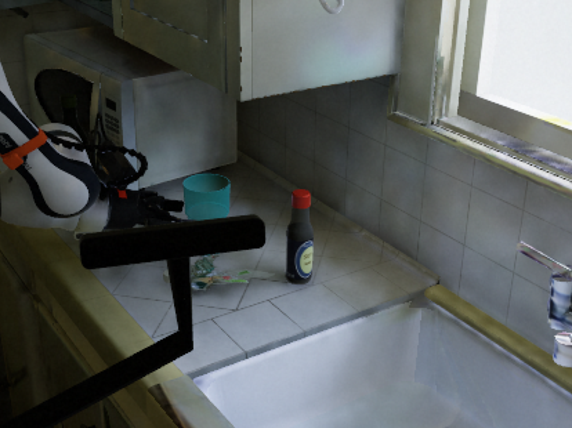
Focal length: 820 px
Depth ordering question: the surface at <250, 254> in front of the surface at <281, 391> relative to the camera? Yes or no?
no
Please give distance of the crumpled plastic wrapper at <206, 280> from the soy sauce bottle at <303, 268>. Report lengths in meters.
0.17 meters
how far away is the surface at <453, 148> from the camera in this shot
Report lengths in meters.
1.34 meters
Can you tell if the surface at <154, 377> is closer to the camera than the crumpled plastic wrapper at <206, 280>? Yes or no?
yes
Is the surface at <50, 95> nearer to the camera than the surface at <134, 209>, or the other way round?
the surface at <134, 209>
What's the spatial distance between the surface at <134, 209> and the surface at <50, 95>? Report lengths in meters.
0.62 meters
